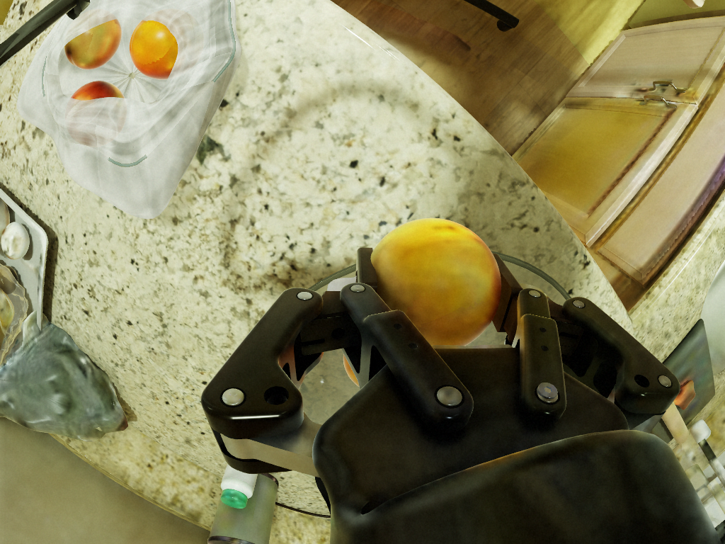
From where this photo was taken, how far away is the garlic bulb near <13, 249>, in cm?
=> 26.7 cm
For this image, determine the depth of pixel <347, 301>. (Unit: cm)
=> 11.2 cm
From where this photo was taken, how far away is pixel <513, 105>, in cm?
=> 105.1 cm
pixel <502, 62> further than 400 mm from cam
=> yep
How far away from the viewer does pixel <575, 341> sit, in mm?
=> 115 mm
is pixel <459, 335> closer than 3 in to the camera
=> nope
